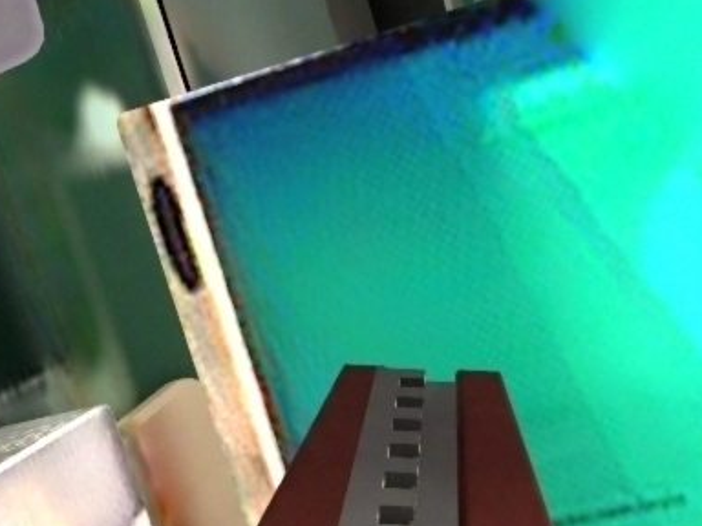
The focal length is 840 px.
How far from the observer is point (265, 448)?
330 millimetres

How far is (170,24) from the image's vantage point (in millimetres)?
638

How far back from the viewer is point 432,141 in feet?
0.987

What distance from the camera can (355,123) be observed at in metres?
0.305

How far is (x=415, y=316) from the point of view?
0.312m

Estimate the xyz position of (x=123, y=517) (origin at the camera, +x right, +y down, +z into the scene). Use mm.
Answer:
(-95, 108, 364)

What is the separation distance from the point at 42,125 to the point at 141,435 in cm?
17.9

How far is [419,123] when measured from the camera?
0.987ft

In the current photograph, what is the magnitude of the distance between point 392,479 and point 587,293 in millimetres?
262

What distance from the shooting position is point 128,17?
0.587 meters

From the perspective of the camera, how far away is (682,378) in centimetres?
29.8

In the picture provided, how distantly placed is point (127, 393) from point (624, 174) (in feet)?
1.033

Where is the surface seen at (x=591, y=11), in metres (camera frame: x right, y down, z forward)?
(0.083, -0.087, 0.284)

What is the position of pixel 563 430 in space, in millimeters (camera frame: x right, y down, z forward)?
(80, 62, 309)

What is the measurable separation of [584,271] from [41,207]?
11.68 inches

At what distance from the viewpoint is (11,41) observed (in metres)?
0.220

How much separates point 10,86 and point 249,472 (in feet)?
0.846
